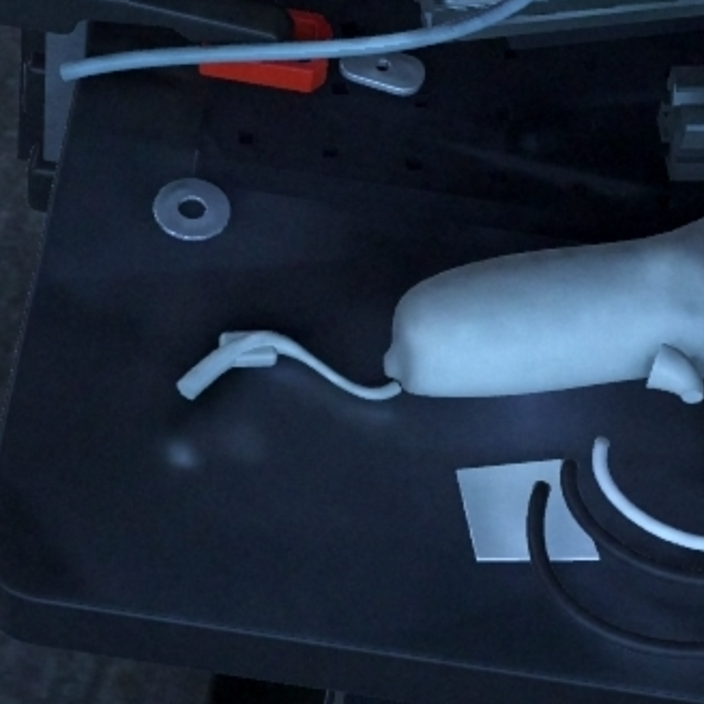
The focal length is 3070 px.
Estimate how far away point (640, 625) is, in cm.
84.0
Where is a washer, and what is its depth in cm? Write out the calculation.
Pixel: (189, 187)
Opposite edges: (154, 209), (229, 209)
Apparent size = 229 − 154 = 75 px
True size ≈ 2.2 cm
Depth = focal length × true size ÷ apparent size = 3070 × 2.2 ÷ 75 = 90.1 cm
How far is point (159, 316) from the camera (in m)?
0.893
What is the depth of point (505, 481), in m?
0.863
